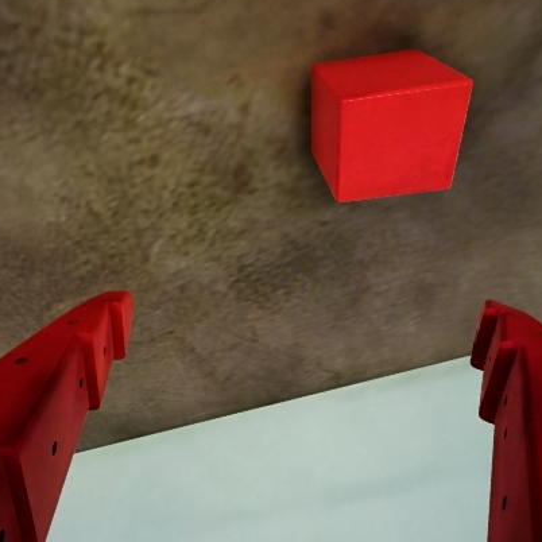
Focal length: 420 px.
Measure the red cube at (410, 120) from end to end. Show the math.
Real span: about 5.0 cm
Edge pixels: (311, 133), (466, 114)
Apparent span = sqrt((466 - 311)^2 + (133 - 114)^2) = 156 px
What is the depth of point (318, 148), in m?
0.154
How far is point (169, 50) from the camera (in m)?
0.146
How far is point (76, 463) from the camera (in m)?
0.322
